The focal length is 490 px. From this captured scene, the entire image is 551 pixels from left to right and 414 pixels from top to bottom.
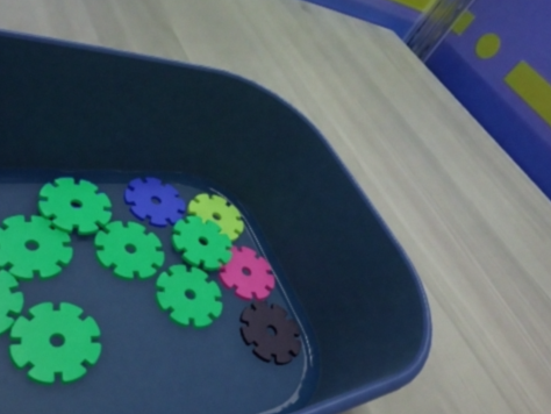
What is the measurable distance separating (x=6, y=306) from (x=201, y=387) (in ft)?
0.269

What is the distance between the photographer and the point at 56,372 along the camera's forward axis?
17.1 cm

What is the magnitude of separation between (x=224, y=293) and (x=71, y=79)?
11.9 cm

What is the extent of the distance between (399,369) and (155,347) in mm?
96

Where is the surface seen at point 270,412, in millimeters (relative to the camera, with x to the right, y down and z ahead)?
(-2, 87, 208)

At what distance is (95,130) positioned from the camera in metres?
0.228

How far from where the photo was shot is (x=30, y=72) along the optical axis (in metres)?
0.194

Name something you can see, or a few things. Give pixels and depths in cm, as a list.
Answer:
- dark blue storage box (85, 122): 22.2 cm
- dark notched disc (279, 351): 22.8 cm
- pink notched disc (257, 273): 25.4 cm
- green snowflake block (200, 320): 21.7 cm

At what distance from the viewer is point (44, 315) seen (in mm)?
182

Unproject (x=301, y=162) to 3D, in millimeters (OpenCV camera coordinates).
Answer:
(14, -23, 259)

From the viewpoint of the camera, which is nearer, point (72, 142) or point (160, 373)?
point (160, 373)

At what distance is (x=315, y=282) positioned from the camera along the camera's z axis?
24.9cm

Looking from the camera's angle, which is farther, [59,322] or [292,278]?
[292,278]

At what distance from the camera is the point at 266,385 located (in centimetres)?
21.5

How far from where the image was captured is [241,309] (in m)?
0.236

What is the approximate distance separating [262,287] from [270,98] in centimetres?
9.8

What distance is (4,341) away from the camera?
17.0 cm
